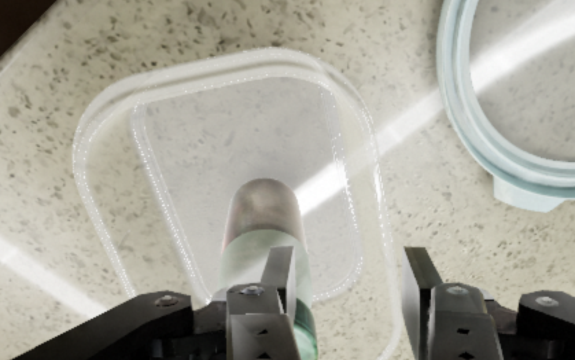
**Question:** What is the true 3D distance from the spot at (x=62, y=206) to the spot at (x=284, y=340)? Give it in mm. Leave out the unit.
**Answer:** 248

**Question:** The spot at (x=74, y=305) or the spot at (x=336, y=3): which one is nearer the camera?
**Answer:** spot at (x=336, y=3)

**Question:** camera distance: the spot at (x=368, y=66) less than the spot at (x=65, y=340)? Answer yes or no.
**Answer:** No

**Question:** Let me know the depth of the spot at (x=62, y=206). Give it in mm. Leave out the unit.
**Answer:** 311

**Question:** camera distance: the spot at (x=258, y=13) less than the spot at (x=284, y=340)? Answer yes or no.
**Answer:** No

